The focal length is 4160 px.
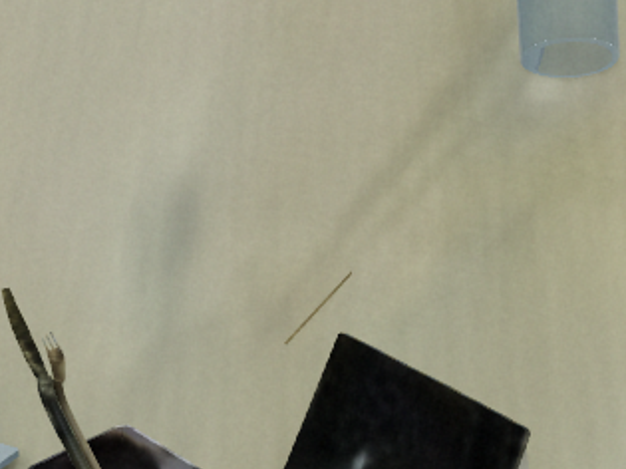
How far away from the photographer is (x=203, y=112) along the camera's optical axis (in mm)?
4064

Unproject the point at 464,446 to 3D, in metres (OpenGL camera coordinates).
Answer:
(0.116, -0.163, -3.201)

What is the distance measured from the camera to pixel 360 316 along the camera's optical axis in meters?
3.645

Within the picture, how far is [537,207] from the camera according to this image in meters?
3.814

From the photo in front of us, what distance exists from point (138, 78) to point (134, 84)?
0.014 m

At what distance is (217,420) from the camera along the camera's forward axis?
3.494 m

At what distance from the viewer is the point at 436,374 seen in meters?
3.538

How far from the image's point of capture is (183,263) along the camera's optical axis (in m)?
3.767

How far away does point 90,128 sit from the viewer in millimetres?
4050

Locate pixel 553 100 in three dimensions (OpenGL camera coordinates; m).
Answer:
(0.232, 0.129, -4.024)

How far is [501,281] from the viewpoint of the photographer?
145.11 inches
